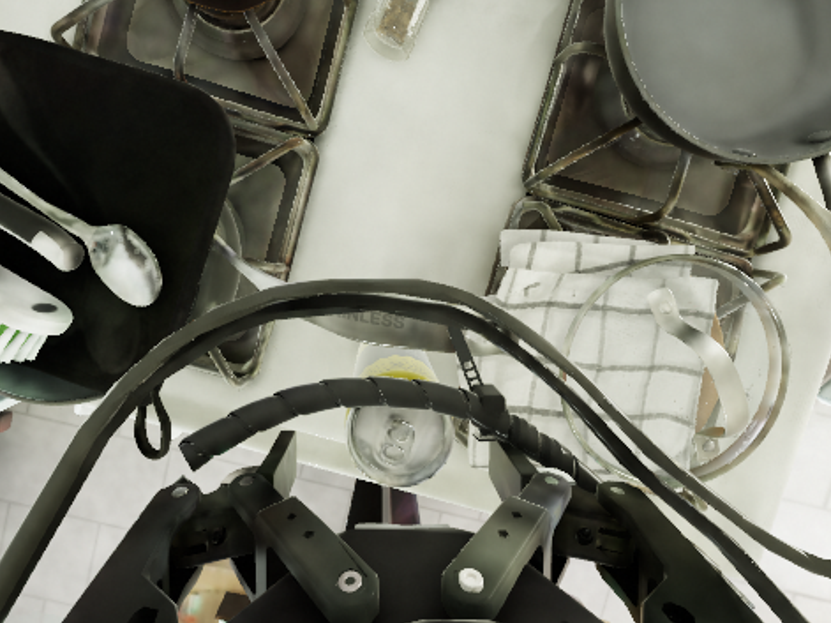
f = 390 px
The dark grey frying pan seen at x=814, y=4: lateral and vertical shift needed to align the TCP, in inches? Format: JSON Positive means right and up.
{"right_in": 12.2, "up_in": 10.5}
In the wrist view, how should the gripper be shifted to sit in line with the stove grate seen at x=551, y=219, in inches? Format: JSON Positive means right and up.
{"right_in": 4.9, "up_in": 4.4}
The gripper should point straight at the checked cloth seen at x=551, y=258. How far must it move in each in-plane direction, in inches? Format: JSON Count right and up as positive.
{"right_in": 4.5, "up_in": 3.3}
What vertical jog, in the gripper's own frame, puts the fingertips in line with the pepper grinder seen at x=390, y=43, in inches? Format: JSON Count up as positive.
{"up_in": 9.7}
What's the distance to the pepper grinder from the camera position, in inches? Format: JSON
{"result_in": 11.5}
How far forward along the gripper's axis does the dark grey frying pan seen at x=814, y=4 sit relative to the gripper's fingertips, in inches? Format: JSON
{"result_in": 4.3}
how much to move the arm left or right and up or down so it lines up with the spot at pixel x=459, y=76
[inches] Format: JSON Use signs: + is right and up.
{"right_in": 2.4, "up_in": 9.2}
